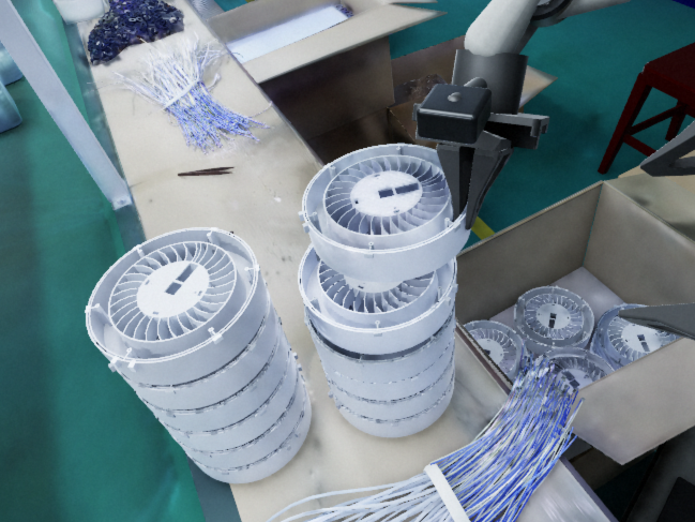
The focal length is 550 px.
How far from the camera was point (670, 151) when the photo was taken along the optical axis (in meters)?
0.300

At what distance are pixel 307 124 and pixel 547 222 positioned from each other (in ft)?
2.878

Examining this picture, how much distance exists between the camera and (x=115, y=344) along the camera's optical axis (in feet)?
1.665

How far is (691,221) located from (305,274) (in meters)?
0.804

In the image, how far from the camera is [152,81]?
1.345 meters

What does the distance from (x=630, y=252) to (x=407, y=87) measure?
116.7cm

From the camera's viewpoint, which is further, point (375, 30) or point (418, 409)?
point (375, 30)

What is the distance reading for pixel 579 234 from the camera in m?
1.173

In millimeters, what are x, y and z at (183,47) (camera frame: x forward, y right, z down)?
(1452, -437, -569)

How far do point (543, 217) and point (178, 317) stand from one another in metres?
0.799

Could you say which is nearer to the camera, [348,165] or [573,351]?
[348,165]

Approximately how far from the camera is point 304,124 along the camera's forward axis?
1689 millimetres

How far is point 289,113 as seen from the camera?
64.52 inches

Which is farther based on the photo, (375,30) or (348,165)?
(375,30)

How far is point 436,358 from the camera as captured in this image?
0.556 m

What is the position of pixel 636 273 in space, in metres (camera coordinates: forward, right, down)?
(1.114, 0.595, 0.026)

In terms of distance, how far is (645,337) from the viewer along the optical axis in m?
1.024
